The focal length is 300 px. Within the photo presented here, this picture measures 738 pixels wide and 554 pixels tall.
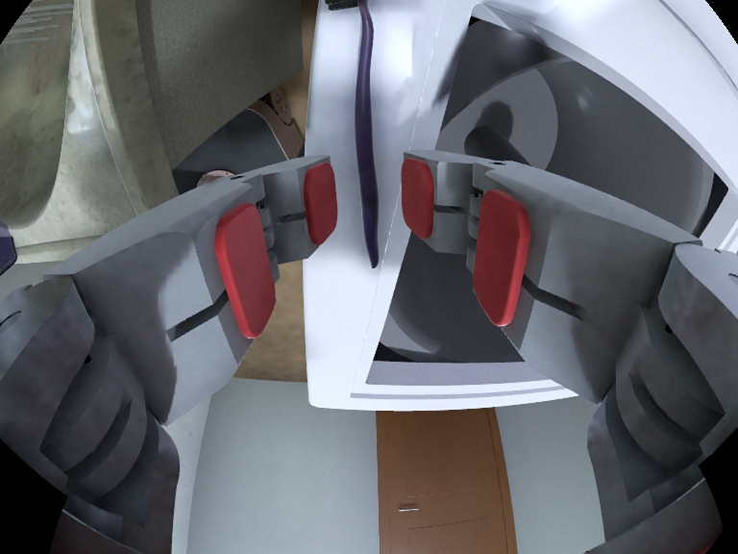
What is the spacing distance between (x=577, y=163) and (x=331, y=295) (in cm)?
62.5

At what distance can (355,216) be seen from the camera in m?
0.187

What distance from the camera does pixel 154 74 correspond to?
0.176 m

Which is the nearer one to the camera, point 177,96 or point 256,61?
point 177,96

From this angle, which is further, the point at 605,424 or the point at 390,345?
the point at 390,345

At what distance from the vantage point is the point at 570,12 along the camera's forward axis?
0.092 metres

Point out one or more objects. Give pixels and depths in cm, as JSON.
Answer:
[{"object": "purple toothbrush", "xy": [369, 213], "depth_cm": 16.5}]

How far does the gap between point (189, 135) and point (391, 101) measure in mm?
248

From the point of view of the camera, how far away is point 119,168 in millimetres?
171

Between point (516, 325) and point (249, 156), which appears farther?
point (249, 156)

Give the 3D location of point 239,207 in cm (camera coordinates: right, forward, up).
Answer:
(-2.9, 6.2, 1.6)

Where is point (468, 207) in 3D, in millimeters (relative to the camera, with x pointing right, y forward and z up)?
(35, 99, 24)

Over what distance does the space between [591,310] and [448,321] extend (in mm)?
453

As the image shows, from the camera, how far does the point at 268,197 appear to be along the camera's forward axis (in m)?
0.097

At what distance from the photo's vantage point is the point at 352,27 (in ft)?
0.349

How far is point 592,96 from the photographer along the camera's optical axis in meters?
0.348

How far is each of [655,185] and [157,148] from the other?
25.37 inches

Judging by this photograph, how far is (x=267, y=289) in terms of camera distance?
7.6 centimetres
